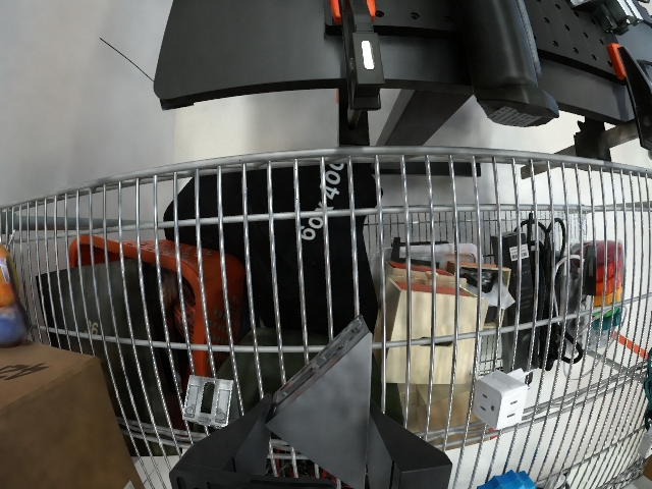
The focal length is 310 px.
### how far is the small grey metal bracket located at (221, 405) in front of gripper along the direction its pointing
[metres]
0.049 metres along the approach axis.

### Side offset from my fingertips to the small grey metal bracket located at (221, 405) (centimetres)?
I'd say 7.8 centimetres left.

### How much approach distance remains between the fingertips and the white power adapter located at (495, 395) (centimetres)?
Around 3.3 centimetres to go.

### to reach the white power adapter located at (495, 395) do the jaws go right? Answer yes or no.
Yes.

